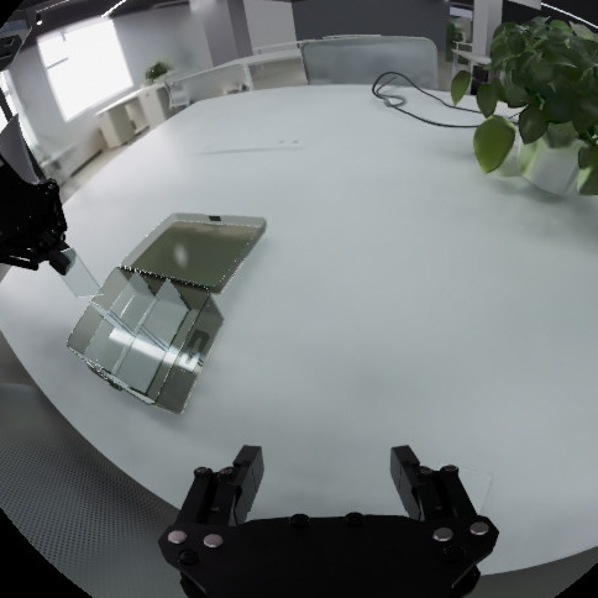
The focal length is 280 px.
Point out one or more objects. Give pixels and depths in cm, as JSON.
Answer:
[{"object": "short clear divider", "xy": [90, 286], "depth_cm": 18.9}, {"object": "long clear divider", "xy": [169, 318], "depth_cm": 26.4}, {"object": "green plant", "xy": [557, 146], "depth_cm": 24.4}, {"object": "grey clear plastic box", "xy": [185, 248], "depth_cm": 31.8}]

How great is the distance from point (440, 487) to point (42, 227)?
307 millimetres

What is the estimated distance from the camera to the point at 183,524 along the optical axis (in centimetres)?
5.9

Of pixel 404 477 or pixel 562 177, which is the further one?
pixel 562 177

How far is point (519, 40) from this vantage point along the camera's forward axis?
0.487 feet

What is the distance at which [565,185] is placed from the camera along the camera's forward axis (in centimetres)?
28.4

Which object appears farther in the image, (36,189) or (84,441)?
(84,441)

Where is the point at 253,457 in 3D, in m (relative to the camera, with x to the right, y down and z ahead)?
(-0.021, 0.070, 0.107)

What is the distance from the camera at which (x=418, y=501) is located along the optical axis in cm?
7.4

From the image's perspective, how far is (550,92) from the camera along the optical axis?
17.0 cm

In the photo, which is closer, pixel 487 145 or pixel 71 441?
pixel 71 441

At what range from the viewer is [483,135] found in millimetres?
298

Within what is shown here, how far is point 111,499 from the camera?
193mm

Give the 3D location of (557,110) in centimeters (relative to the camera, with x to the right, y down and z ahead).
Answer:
(30.5, -21.5, 16.5)

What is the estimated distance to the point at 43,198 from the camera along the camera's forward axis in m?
0.157

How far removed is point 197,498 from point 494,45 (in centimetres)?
60.8

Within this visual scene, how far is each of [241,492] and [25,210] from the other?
0.252 meters

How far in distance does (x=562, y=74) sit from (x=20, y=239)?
57.8 cm
